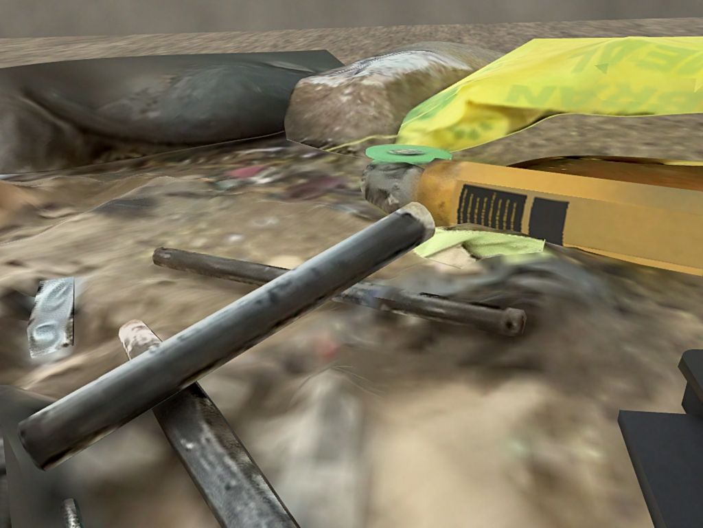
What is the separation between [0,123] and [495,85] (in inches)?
25.23

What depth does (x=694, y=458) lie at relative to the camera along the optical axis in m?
0.27

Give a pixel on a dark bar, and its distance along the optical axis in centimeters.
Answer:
(395, 295), 39.3 centimeters

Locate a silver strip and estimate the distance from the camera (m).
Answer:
(47, 325), 0.414 m

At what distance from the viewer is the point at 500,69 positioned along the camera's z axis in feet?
2.77

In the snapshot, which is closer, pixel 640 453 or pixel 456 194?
pixel 640 453

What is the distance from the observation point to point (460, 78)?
1042 millimetres

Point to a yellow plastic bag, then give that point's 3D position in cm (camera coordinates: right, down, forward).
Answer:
(522, 104), at (19.8, -18.4, 68.3)

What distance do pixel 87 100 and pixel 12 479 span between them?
0.73 m

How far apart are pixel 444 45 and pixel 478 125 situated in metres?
0.65

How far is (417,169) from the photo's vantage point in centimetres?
57.9

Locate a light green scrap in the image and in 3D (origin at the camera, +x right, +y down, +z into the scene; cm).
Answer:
[456, 249], at (8.0, -1.1, 45.3)

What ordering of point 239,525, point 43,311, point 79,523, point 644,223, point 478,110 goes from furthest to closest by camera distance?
point 478,110, point 644,223, point 43,311, point 79,523, point 239,525

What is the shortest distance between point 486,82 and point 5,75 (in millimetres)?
649

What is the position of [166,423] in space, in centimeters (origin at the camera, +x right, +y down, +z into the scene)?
(-9.0, 7.8, 28.8)

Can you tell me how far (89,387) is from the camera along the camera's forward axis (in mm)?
272

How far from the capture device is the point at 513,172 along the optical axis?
52.9 cm

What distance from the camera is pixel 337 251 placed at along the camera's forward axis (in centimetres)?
33.2

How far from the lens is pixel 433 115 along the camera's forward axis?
742 mm

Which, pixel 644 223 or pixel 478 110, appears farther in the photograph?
pixel 478 110

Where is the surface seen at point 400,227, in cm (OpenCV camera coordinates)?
(2.9, -2.1, 34.8)
